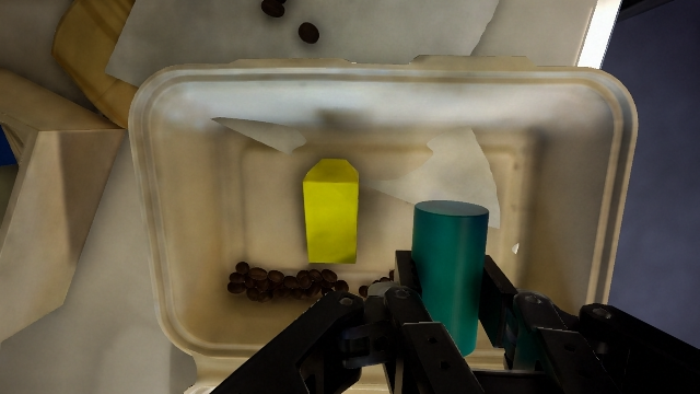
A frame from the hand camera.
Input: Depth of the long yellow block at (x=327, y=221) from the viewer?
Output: Approximately 20.8 cm
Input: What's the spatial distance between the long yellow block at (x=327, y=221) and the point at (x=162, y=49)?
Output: Approximately 12.9 cm
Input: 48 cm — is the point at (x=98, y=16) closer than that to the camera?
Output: Yes
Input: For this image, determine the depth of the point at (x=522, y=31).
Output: Approximately 20.8 cm
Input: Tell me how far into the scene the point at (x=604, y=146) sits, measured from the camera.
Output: Approximately 18.1 cm
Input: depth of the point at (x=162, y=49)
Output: Approximately 20.1 cm
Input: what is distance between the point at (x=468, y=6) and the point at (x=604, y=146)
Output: Approximately 10.1 cm
